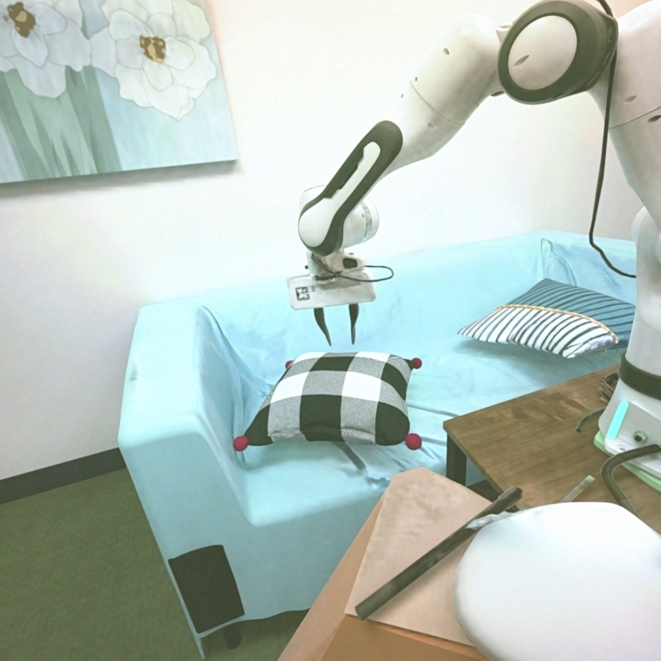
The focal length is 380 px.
Question: I need to know: is point <458, 21> nearer the camera than the black rod seen at <432, 560> is?
Answer: no

Question: Between point <58, 243> and point <316, 376>, which is nearer the lens?
Answer: point <316, 376>

Question: depth check: point <522, 569> vs point <143, 15>, which is farther
Answer: point <143, 15>

Question: Let me know the depth of point <651, 601>. Measure in cm. Roughly is fine. Spell it out.
Answer: thirty-four centimetres

Question: how far point <522, 569> from the black rod seen at <432, 560>
Measure in cm. Roughly is fine. Spell it out.
Answer: eleven centimetres

Question: Estimate how far from the lens point <169, 231> is. Measure in cm. Roughly is fine. Spell it out.
Answer: one hundred thirty-five centimetres

